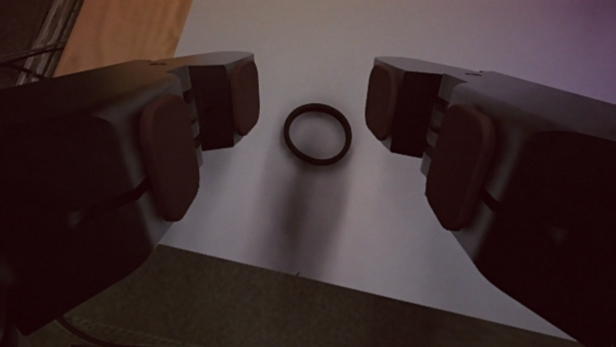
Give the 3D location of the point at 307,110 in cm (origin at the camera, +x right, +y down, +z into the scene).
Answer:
(0.0, -4.4, 19.5)

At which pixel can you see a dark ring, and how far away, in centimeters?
(344, 123), 19.2 centimeters

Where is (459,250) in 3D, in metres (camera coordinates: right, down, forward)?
(0.102, 0.051, 0.189)

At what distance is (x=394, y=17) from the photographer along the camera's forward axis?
21.5 centimetres

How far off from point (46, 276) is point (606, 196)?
9.2 cm

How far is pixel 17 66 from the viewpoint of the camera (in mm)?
751

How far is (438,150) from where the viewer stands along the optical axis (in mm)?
77

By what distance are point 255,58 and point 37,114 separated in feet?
0.589

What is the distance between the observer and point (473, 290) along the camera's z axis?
0.605 ft

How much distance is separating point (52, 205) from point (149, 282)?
81.3 cm

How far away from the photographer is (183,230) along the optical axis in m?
0.185

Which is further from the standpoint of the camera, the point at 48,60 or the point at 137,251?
the point at 48,60

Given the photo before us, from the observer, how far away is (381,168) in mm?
196

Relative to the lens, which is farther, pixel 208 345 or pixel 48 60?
pixel 48 60

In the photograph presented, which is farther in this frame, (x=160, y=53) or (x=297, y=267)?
(x=160, y=53)

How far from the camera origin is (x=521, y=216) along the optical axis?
0.184ft

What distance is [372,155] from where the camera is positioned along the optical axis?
0.197 metres

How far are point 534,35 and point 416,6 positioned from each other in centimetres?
9.4
